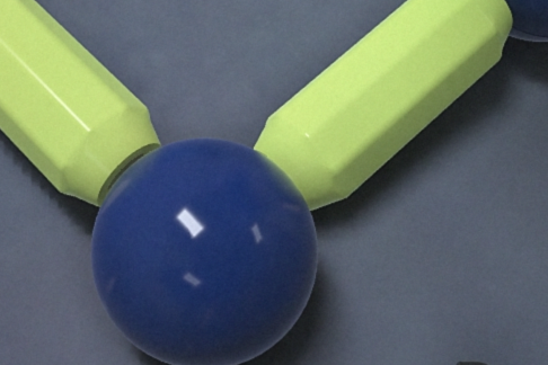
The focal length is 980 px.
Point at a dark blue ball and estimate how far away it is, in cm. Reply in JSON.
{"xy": [236, 284], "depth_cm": 13.4}
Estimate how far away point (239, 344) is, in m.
0.138
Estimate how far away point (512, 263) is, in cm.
16.8
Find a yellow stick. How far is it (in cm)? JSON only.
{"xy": [17, 63], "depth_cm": 15.7}
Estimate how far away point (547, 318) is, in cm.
16.3
